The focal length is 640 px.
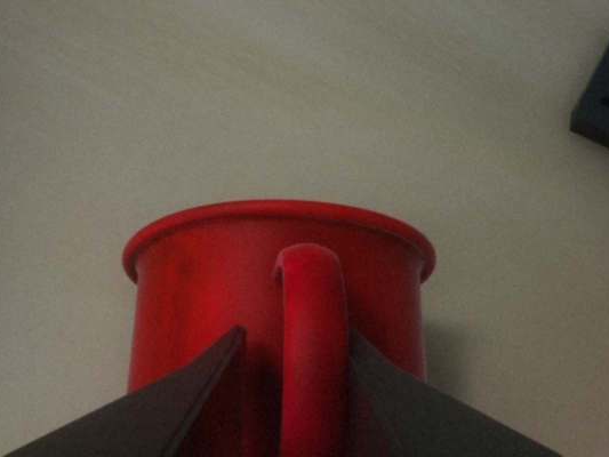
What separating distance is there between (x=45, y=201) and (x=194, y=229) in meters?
0.113

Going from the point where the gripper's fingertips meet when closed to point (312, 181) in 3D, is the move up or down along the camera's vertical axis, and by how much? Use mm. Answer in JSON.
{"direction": "up", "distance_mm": 45}

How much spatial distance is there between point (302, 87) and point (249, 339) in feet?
0.517

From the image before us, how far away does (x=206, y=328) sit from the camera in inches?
5.57

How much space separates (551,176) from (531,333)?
6.8cm

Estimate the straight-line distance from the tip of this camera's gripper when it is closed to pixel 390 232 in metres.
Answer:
0.041

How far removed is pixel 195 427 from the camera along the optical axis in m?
0.082

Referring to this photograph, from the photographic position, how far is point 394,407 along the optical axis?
8.5 cm

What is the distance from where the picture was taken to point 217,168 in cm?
25.1

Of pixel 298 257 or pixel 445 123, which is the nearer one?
pixel 298 257

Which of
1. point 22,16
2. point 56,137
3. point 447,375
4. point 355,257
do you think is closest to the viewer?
point 355,257

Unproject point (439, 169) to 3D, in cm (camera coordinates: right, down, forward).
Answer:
(5.4, -2.4, 25.7)

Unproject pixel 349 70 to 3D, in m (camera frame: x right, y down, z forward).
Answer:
(0.019, -0.068, 0.277)

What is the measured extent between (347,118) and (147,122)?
8.1cm

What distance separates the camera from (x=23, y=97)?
0.259 metres

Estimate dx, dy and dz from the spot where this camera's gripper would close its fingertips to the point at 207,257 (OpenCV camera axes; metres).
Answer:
(-0.020, -0.019, 0.016)

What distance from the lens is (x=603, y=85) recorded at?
26.9 cm

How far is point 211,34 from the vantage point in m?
0.281

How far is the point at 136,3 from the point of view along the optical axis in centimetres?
28.6

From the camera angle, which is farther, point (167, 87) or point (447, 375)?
point (167, 87)

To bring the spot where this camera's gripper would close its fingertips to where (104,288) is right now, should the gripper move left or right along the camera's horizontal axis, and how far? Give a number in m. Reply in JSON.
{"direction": "left", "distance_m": 0.068}

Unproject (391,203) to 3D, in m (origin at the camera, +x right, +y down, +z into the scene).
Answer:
(0.034, -0.010, 0.249)

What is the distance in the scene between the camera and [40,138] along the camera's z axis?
0.251 m

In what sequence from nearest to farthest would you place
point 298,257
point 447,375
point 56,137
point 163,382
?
point 163,382, point 298,257, point 447,375, point 56,137

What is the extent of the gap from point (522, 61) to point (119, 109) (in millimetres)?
176

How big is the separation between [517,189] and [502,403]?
86mm
